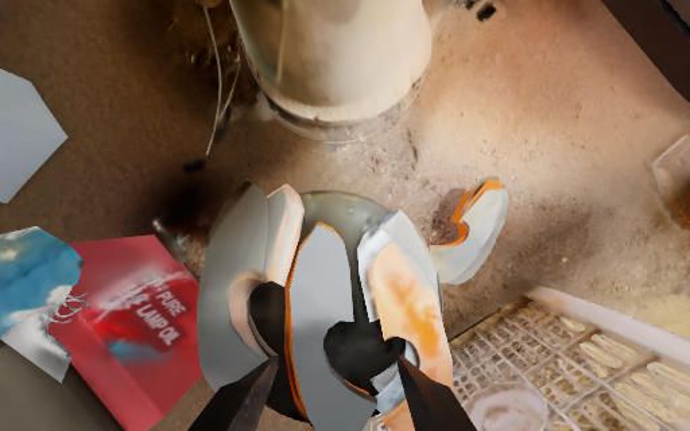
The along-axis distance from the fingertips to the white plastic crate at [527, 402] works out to 0.14 m.
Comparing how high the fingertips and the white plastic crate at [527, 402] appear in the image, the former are higher.
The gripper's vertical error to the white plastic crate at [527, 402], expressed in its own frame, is 0.12 m down.
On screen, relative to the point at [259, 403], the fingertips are higher.
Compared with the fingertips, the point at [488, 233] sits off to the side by 0.21 m to the right.
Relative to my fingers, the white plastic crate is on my right.
